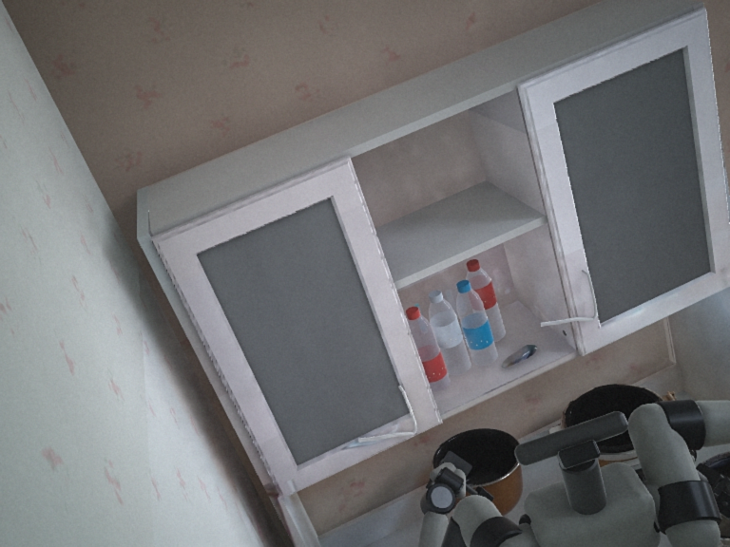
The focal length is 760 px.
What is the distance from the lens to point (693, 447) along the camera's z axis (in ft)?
4.237

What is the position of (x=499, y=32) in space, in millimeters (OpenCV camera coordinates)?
(302, -541, 1709)

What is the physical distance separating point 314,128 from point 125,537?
1.000 meters

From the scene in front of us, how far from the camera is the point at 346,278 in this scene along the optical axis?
1476 millimetres

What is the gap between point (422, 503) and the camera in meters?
1.589

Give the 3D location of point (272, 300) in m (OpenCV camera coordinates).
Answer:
(-0.176, 0.052, 1.448)

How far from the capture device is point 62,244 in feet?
3.447

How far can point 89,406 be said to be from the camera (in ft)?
2.780

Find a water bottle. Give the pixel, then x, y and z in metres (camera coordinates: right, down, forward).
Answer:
(481,341), at (0.266, 0.155, 1.737)

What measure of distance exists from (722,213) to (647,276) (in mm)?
212

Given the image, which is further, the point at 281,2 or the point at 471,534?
the point at 281,2

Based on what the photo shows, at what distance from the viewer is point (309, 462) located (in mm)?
1605

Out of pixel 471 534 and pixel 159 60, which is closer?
pixel 471 534

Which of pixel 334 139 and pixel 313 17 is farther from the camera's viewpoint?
pixel 313 17

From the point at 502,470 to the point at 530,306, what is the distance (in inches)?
17.28

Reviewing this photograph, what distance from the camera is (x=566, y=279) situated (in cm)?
162.2

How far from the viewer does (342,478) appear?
204.1cm

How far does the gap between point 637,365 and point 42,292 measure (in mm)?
1779

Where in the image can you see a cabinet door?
(313,290)
